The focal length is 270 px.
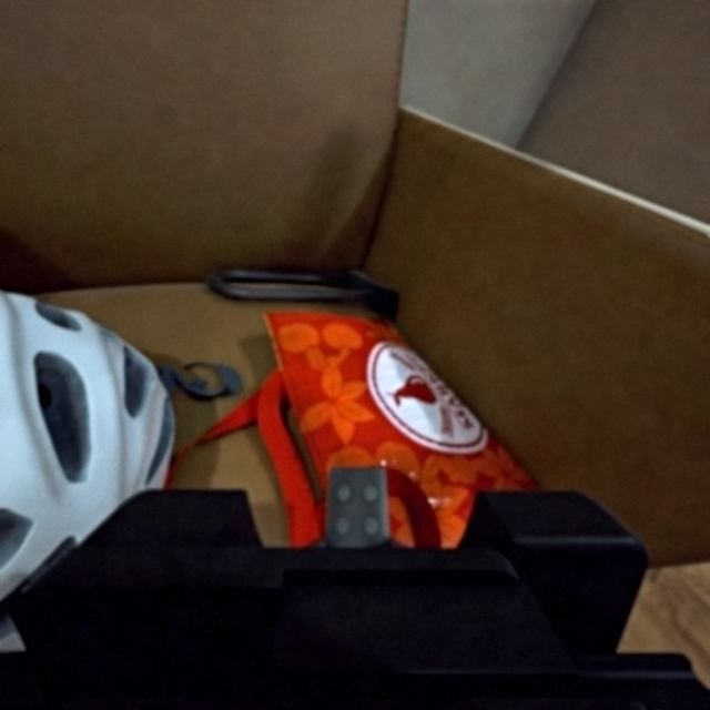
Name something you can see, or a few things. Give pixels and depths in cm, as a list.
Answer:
- dark u-shaped bar [366,286]: 46.1 cm

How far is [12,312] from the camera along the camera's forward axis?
146 mm

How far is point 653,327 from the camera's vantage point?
191 millimetres

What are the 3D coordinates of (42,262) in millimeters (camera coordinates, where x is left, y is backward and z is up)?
(400, -347, 119)

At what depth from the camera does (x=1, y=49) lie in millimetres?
239

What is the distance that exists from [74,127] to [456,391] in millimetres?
517

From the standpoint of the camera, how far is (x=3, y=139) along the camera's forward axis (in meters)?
0.26

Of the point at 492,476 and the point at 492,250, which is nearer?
the point at 492,476

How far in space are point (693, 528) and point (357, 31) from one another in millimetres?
595

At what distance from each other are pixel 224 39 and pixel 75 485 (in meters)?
0.43

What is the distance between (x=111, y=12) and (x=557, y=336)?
51.2 cm

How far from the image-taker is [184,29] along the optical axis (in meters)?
0.28

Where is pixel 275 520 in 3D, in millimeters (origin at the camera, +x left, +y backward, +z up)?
(58, -198, -121)

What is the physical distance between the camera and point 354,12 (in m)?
0.33

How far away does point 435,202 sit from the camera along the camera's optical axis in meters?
0.36

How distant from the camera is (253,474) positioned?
0.722 feet

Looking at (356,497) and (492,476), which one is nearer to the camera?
(356,497)

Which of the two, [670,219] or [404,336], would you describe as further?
[404,336]
